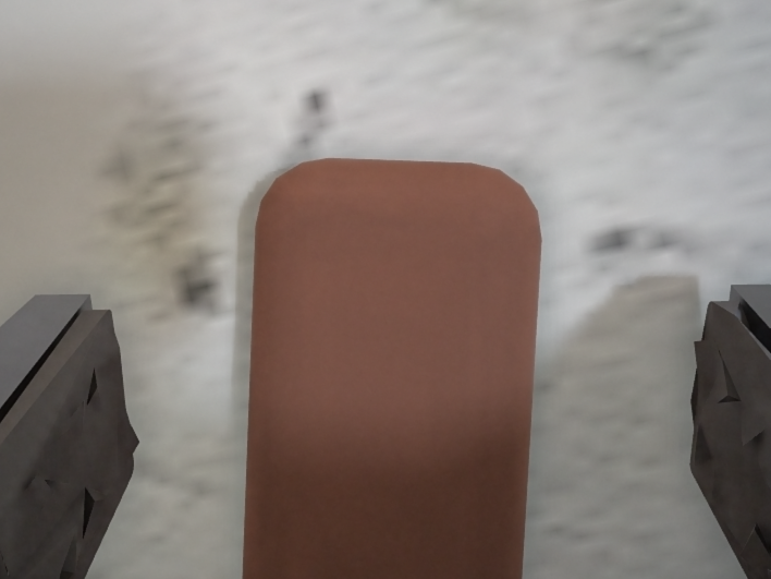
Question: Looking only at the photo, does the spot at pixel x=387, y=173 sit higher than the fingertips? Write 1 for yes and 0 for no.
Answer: 1

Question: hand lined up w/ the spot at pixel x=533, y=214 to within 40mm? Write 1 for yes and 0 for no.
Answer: 1

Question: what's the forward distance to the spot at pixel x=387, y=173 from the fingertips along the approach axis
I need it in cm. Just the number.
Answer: 0.7

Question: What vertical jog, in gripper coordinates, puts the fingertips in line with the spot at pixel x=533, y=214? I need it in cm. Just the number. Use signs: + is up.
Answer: 1.3

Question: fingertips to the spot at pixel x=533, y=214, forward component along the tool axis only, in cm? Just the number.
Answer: 0.5

